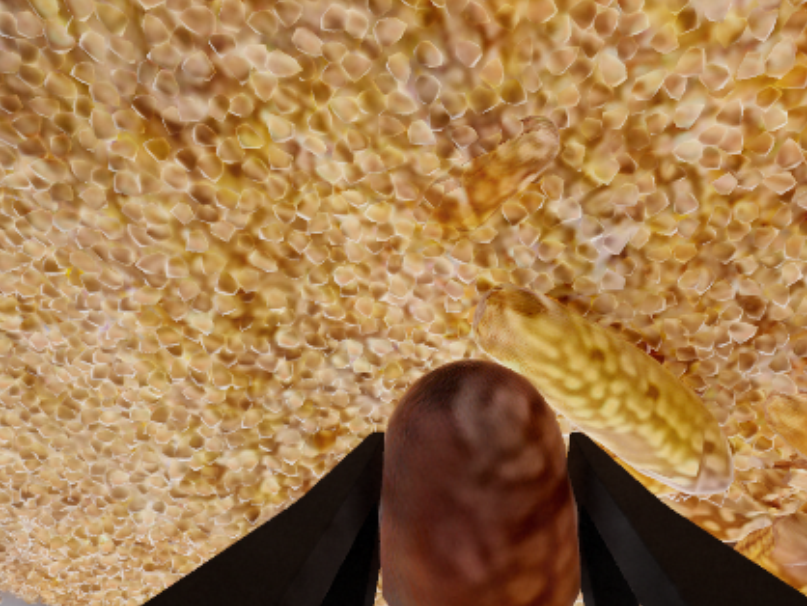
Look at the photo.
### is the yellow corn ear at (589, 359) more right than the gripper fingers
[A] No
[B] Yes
B

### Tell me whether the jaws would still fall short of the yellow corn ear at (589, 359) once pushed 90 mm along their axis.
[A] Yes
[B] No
B

